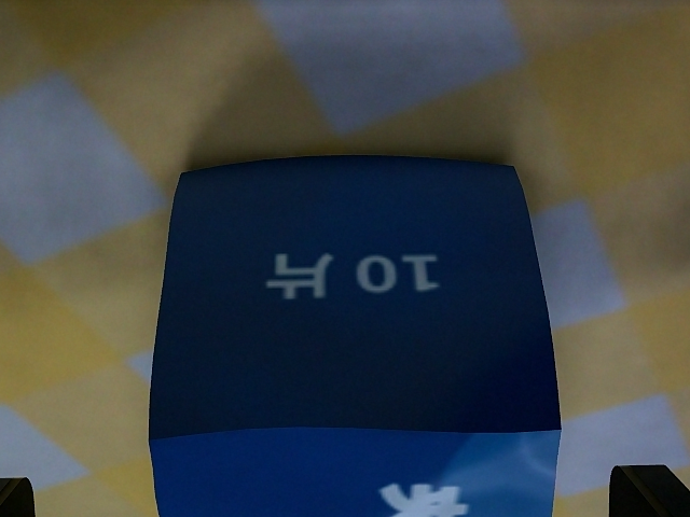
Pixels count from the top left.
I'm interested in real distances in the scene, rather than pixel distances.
The distance of point 115,389 from point 688,246 is about 10.5 centimeters.
Checking point 688,246 against point 397,11, the farther from the camera turns out to be point 688,246.
The actual distance between point 528,270 and point 587,494 is close to 10.4 centimeters.
